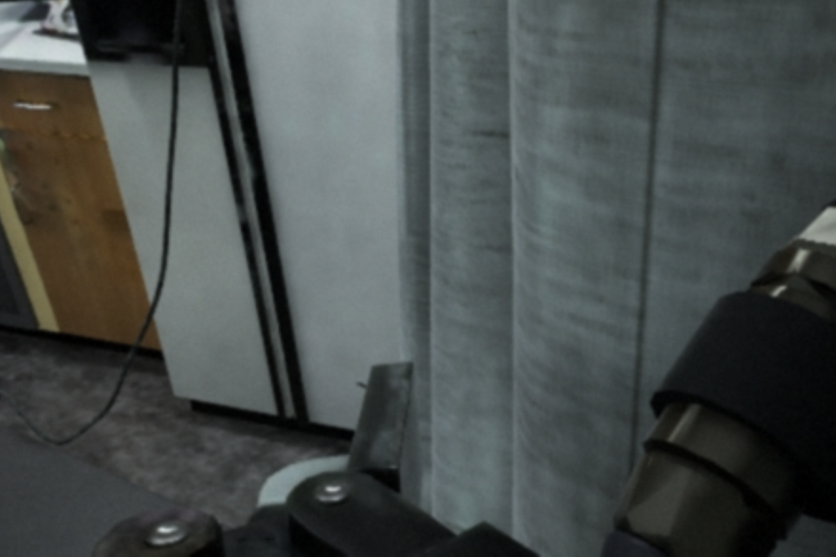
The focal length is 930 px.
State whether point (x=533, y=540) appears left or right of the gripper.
left
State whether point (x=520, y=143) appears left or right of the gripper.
left
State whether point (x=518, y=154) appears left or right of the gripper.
left
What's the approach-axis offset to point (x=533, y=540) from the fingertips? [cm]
1.3 centimeters
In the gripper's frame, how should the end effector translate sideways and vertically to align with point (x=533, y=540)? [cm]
1.9 centimeters to the left, 4.6 centimeters down
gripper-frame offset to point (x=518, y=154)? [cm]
2.4 centimeters to the left, 3.7 centimeters up, 1.2 centimeters forward
